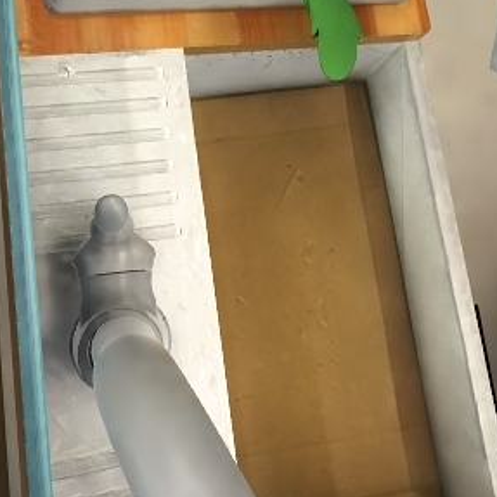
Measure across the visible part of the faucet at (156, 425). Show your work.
True size: about 1.9 cm
Endpoints: (114, 450), (200, 401)
Size in pixels = sqrt((200 - 114)^2 + (450 - 401)^2) = 99 px
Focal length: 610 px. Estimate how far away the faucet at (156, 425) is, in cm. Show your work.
Distance from the camera = focal length * true size / size in pixels = 610 * 1.9 / 99 = 11.7 cm
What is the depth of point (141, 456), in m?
0.117
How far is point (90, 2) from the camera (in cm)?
34.1
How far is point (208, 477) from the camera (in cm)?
11.3
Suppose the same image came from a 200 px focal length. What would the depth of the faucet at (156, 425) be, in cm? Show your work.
Distance from the camera = focal length * true size / size in pixels = 200 * 1.9 / 99 = 3.8 cm
